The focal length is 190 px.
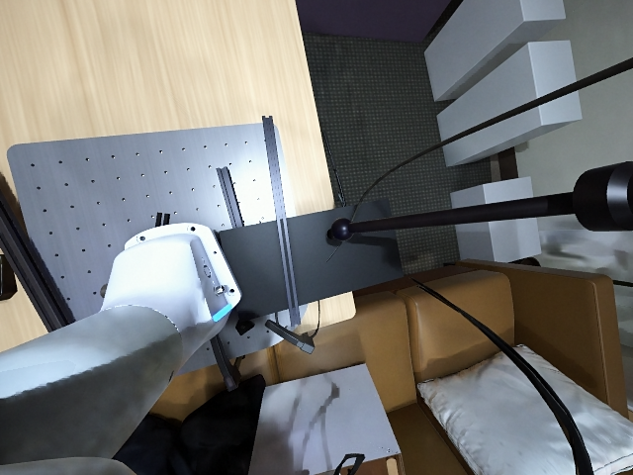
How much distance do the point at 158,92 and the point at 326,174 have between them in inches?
14.60

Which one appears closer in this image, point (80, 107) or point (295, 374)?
point (80, 107)

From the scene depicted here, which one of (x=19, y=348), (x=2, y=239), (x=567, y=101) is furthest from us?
(x=567, y=101)

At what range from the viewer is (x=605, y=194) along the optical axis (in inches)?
4.88

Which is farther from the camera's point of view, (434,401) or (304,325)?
(434,401)

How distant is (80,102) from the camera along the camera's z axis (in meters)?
0.345

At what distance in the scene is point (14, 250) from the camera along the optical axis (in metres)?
0.300

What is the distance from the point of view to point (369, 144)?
126.2cm

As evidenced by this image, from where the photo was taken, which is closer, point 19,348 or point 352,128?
point 19,348

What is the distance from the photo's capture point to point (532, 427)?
1.910 ft

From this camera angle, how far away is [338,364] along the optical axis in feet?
2.385

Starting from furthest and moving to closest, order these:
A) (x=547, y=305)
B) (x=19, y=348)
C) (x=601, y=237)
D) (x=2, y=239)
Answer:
(x=601, y=237) > (x=547, y=305) > (x=2, y=239) > (x=19, y=348)

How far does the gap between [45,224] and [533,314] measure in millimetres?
1635

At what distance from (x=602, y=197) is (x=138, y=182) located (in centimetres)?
58.0

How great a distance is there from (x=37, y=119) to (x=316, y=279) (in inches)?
22.97

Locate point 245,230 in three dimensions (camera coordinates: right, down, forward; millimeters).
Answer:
(-136, -14, 359)

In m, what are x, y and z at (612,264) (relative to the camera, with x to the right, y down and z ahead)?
(1.631, 0.150, 1.026)

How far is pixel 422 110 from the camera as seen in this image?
1.333m

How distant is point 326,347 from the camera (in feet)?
2.376

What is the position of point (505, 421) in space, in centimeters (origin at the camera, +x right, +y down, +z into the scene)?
(61.7, 59.8, 60.7)

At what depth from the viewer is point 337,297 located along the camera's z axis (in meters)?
0.441

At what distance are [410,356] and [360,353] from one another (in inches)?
11.93

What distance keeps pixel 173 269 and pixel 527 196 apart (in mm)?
1853
